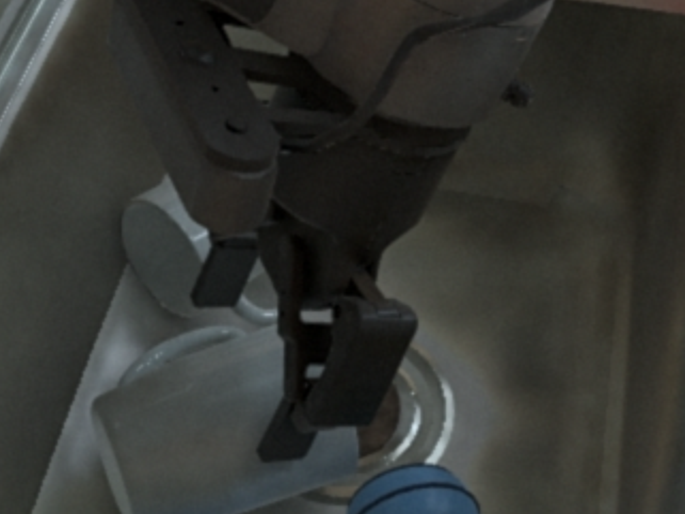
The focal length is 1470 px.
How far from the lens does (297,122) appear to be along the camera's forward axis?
1.702ft

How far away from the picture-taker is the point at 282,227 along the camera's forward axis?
0.61m

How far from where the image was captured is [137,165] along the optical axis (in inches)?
30.66

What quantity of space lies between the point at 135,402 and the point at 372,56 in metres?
0.21

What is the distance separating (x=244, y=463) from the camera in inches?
24.99

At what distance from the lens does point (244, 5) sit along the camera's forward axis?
539 mm

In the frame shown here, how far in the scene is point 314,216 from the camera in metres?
0.57

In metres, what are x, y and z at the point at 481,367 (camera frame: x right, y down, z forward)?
(0.071, 0.057, 0.749)

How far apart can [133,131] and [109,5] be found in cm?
8.1

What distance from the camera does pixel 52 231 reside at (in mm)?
667

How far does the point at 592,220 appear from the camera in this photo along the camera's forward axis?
80.6 centimetres

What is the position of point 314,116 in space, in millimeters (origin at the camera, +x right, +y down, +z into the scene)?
(-10, -50, 527)

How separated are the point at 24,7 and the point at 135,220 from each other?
14.0 cm

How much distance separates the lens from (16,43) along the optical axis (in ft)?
2.10

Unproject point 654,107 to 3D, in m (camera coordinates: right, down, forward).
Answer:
(0.160, -0.077, 0.744)
